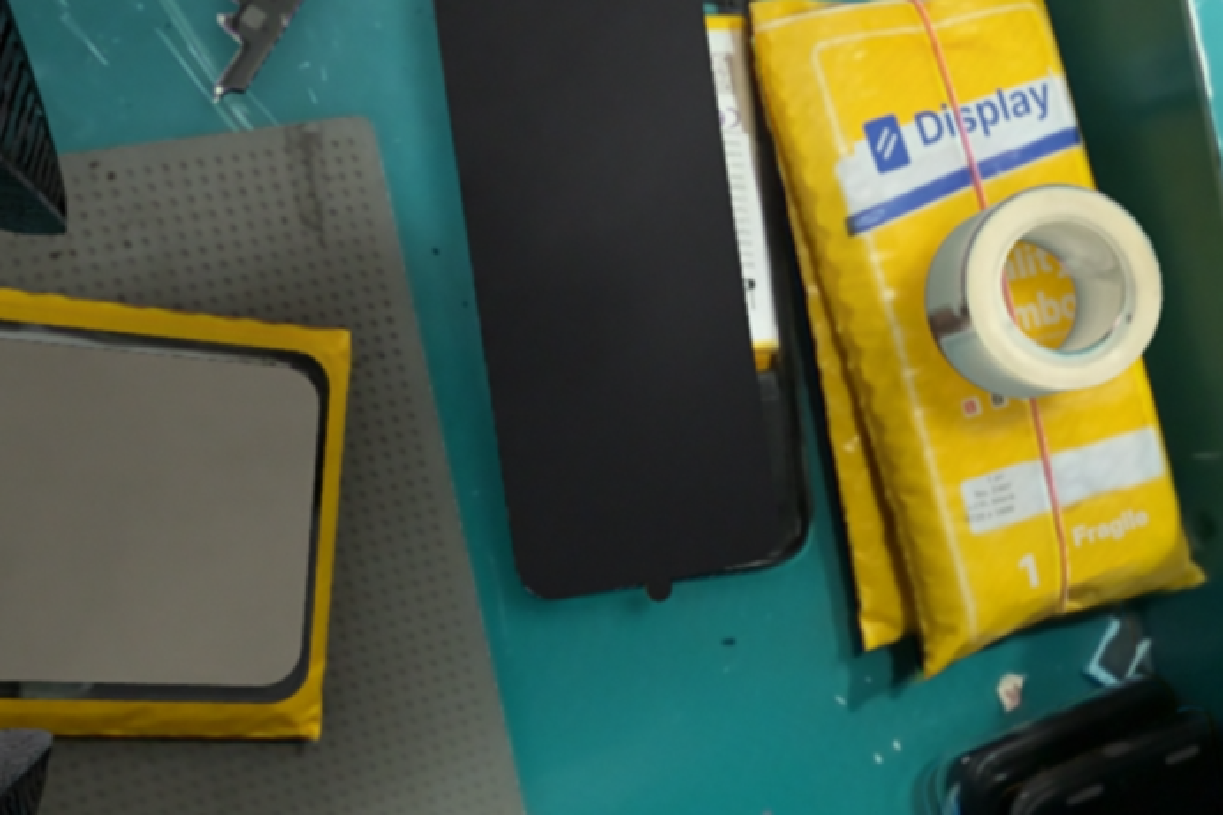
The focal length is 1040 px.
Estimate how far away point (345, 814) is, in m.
0.241
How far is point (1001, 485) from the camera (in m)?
0.260
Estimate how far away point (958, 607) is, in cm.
25.7
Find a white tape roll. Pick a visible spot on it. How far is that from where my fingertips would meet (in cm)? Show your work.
Where the fingertips would meet: at (72, 481), depth ~ 19.5 cm
White tape roll: at (1075, 232), depth ~ 25.0 cm
Ahead = object depth - fingertip depth = 25.0 - 19.5 = 5.5 cm
Right of the fingertips ~ 21.9 cm
Down from the fingertips ~ -5.9 cm
Total distance = sqrt(ahead**2 + right**2 + down**2) = sqrt(5.5**2 + 21.9**2 + (-5.9)**2) = 23.3 cm
